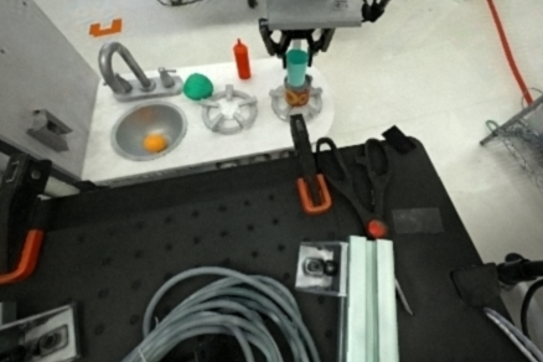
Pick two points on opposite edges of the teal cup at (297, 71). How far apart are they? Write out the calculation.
True size ≈ 7.7 cm
Endpoints: (297, 49), (297, 86)
Apparent size = 86 - 49 = 37 px
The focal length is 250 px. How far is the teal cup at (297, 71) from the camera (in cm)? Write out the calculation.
Distance from the camera = focal length · true size / apparent size = 250 · 7.7 / 37 = 52.0 cm
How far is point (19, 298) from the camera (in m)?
0.208
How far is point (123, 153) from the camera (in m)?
0.554
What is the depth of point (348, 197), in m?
0.276
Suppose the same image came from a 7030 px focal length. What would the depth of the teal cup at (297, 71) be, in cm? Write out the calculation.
Distance from the camera = focal length · true size / apparent size = 7030 · 7.7 / 37 = 1463.0 cm
